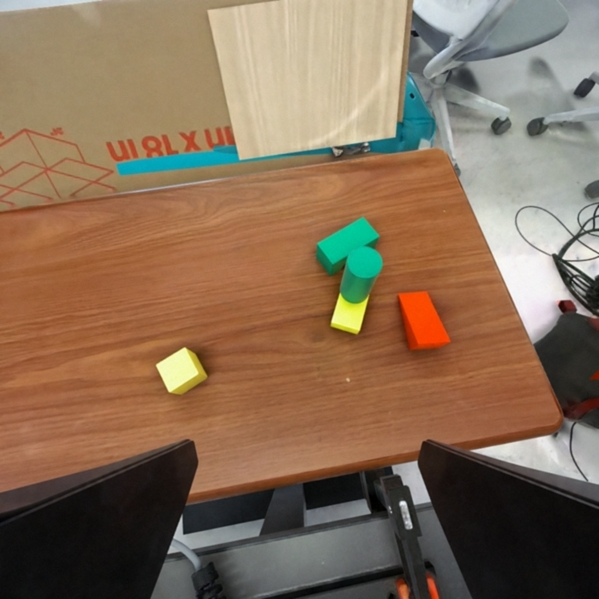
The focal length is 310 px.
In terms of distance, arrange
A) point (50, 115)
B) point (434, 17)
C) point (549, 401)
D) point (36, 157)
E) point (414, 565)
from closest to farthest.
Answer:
point (414, 565) → point (549, 401) → point (50, 115) → point (36, 157) → point (434, 17)

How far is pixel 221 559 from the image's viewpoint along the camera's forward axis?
0.261 meters

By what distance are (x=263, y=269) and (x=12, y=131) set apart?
34.8cm

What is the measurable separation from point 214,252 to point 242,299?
2.61 inches

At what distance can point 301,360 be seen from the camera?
31.0 cm

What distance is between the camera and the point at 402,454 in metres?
0.280

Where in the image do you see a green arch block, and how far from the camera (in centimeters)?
(342, 244), 32.2 centimeters

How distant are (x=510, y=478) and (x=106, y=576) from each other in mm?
79

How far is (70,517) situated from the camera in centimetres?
4.9

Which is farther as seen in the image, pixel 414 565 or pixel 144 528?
pixel 414 565

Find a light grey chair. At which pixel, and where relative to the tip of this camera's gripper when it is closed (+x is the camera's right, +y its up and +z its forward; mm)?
(539, 122), offset (1010, 799, 1224)

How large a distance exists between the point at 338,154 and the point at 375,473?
392 mm

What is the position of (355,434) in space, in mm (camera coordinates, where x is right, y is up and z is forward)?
(51, -123, 286)

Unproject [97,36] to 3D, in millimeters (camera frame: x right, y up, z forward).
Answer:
(-214, 279, 333)

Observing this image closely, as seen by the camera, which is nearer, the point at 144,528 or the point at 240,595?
the point at 144,528

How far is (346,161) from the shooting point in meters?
0.398

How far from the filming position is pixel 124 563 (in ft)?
0.211

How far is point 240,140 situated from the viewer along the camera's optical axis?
1.350ft

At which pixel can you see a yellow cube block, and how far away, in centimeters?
(174,372), 27.8 centimeters

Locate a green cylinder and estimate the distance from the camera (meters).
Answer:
(369, 268), 0.260 meters

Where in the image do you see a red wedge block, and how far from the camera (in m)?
(428, 322), 0.303 m

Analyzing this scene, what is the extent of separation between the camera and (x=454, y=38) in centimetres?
92.6

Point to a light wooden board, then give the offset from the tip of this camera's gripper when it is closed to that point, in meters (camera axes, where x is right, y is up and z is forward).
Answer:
(280, 51), offset (-0.025, 0.334, 0.255)
